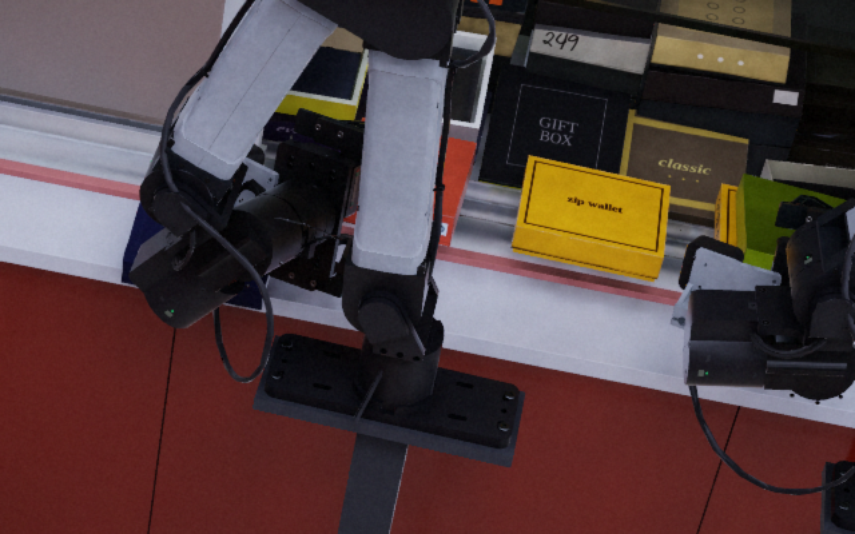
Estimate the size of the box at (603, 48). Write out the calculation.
Actual size ≈ 10.6 cm
Endpoints: (533, 34), (647, 57)
Size in pixels = √((647 − 533)² + (57 − 34)²) = 116 px
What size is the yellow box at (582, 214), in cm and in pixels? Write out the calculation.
Actual size ≈ 12.8 cm
Endpoints: (519, 201), (666, 233)
Size in pixels = √((666 − 519)² + (233 − 201)²) = 150 px
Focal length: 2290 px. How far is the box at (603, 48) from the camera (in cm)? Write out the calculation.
Depth = focal length × actual size ÷ size in pixels = 2290 × 10.6 ÷ 116 = 209.3 cm
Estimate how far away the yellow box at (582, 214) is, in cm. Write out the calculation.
Depth = focal length × actual size ÷ size in pixels = 2290 × 12.8 ÷ 150 = 195.4 cm
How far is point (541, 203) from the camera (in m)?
1.96
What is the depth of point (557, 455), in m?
2.01
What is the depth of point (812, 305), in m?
1.65
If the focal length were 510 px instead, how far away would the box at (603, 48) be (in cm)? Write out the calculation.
Depth = focal length × actual size ÷ size in pixels = 510 × 10.6 ÷ 116 = 46.6 cm
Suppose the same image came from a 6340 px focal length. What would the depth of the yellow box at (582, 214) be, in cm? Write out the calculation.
Depth = focal length × actual size ÷ size in pixels = 6340 × 12.8 ÷ 150 = 541.0 cm
